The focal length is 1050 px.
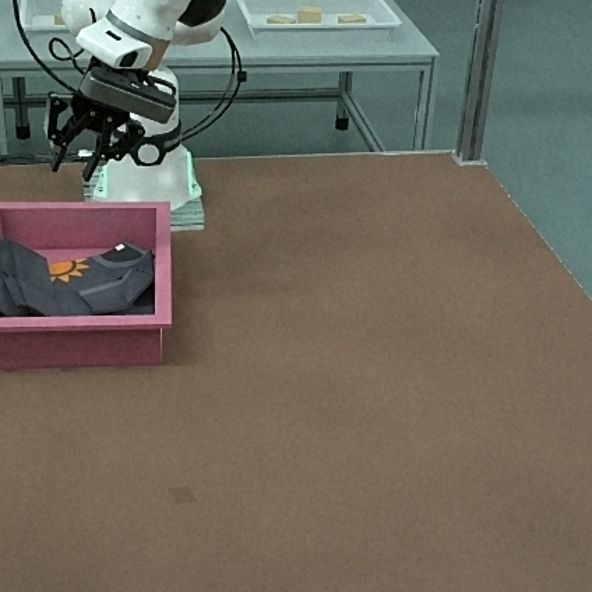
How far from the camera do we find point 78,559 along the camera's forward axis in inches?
45.94

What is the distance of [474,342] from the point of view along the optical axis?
5.088ft

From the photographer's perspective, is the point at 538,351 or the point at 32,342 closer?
the point at 32,342

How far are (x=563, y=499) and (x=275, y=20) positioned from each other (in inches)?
78.65

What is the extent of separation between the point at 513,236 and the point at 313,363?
1.742 feet

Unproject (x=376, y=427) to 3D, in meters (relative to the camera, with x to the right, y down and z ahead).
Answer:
(0.104, 0.171, 1.377)

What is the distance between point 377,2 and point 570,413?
1.990 m

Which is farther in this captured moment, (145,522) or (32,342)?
(32,342)

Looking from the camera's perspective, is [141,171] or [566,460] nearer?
[566,460]

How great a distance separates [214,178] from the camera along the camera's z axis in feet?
6.441

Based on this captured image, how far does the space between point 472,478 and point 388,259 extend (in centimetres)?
52.7

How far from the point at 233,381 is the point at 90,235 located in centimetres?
41.5

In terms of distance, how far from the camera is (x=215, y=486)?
127.2 centimetres

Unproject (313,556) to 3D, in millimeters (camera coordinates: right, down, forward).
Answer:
(20, 289, 1186)

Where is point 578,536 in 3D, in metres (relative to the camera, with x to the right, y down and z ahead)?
(0.328, 0.279, 1.230)

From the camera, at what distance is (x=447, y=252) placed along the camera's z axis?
1.773m

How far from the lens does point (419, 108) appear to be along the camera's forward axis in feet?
9.817

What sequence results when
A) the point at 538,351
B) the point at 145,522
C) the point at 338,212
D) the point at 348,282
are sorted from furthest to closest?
the point at 338,212, the point at 348,282, the point at 538,351, the point at 145,522

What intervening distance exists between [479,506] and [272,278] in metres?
0.557

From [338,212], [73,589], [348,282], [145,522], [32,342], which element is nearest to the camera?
[73,589]

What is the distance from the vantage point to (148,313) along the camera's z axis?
1557mm

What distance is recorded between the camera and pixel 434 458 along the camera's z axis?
133.2 centimetres

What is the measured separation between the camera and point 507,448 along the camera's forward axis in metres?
1.354
